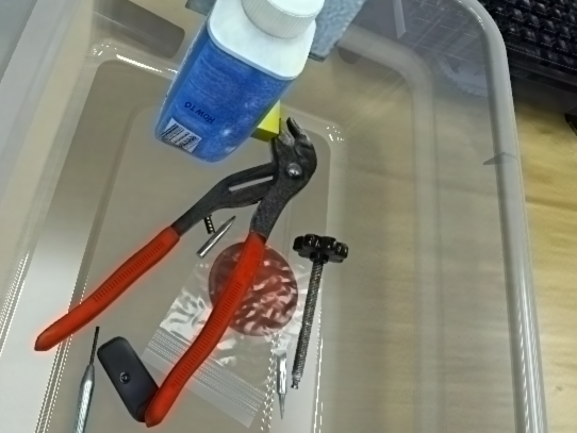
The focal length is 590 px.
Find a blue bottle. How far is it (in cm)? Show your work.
Location: (235, 82)
Edge pixels: (188, 49), (279, 99)
Size in the image = √((279 - 188)² + (99 - 49)²) = 104 px
Actual size ≈ 5.9 cm
Depth = focal length × actual size / size in the image = 590 × 5.9 / 104 = 33.5 cm
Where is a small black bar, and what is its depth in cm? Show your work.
Location: (131, 381)
Edge pixels: (115, 388), (146, 368)
Size in the image = √((146 - 115)² + (388 - 368)²) = 37 px
Actual size ≈ 2.0 cm
Depth = focal length × actual size / size in the image = 590 × 2.0 / 37 = 31.9 cm
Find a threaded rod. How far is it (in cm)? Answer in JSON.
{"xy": [314, 251], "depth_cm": 39.5}
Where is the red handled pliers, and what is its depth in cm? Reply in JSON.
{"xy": [290, 161], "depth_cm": 42.5}
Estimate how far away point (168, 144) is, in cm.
40.3
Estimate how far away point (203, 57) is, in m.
0.32
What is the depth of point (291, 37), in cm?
31.1
